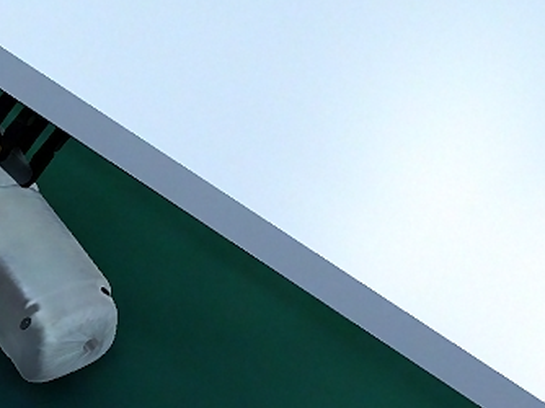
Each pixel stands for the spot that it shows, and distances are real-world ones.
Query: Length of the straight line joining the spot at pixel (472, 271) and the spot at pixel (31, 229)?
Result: 61.6 centimeters.
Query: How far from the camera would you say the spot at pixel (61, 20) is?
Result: 114.0 centimeters.
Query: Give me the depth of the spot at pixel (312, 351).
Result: 169.0 centimeters.
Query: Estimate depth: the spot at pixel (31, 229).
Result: 165.1 centimeters.
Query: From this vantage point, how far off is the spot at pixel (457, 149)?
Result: 112.2 centimeters.
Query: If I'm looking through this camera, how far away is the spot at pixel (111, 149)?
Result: 111.0 centimeters.
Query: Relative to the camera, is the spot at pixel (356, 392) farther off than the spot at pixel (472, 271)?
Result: Yes.
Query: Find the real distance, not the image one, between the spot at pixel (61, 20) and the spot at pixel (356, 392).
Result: 57.7 centimeters.
